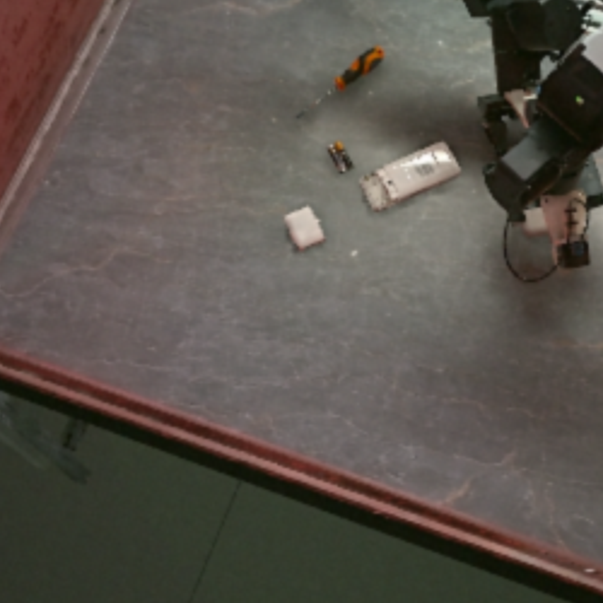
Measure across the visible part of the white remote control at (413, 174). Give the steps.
Physical size ≈ 12.5 cm
Endpoints: (366, 195), (453, 157)
Size in pixels = √((453 − 366)² + (195 − 157)²) = 95 px
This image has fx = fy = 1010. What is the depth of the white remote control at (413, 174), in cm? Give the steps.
Depth = focal length × physical size ÷ size in pixels = 1010 × 12.5 ÷ 95 = 132.9 cm
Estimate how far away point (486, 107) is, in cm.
128.1
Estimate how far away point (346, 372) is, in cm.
127.4
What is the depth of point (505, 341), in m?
1.27
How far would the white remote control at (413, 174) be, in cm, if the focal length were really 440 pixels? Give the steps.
Depth = focal length × physical size ÷ size in pixels = 440 × 12.5 ÷ 95 = 57.9 cm
